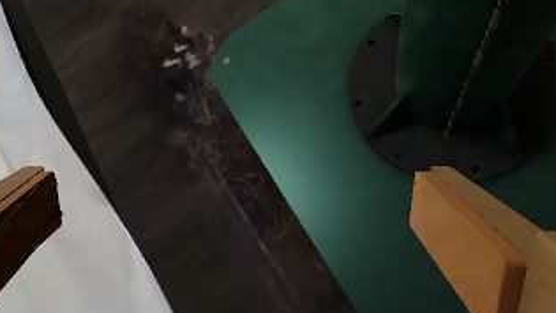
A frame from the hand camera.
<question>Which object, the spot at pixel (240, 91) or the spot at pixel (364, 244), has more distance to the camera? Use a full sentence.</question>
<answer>Ranking the spot at pixel (240, 91) and the spot at pixel (364, 244) by depth, the farther comes out as the spot at pixel (240, 91).</answer>
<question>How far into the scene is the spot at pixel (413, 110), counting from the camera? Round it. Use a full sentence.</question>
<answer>Along the camera's viewing axis, the spot at pixel (413, 110) is 54 cm out.</answer>
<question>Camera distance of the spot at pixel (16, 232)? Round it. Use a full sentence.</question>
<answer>The distance between the lens and the spot at pixel (16, 232) is 7 cm.</answer>
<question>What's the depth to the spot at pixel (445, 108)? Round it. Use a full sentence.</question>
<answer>The spot at pixel (445, 108) appears at a camera distance of 49 cm.</answer>
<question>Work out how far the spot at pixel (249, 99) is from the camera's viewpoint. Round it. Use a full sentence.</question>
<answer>The camera depth at the spot at pixel (249, 99) is 63 cm.</answer>
